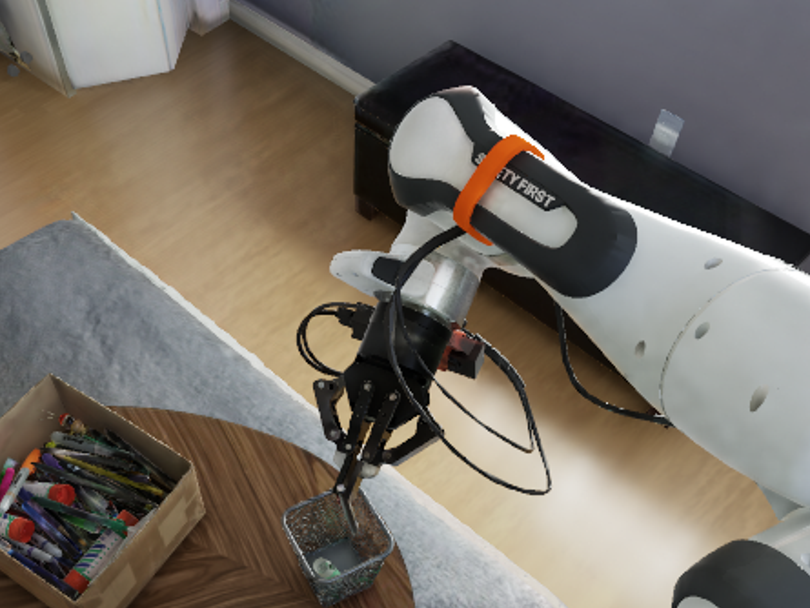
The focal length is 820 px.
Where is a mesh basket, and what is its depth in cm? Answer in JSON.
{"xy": [346, 548], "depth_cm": 98.3}
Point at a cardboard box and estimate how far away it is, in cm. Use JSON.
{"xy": [131, 565], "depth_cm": 89.5}
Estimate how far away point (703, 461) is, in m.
2.153
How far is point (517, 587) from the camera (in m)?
1.505
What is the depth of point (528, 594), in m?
1.502
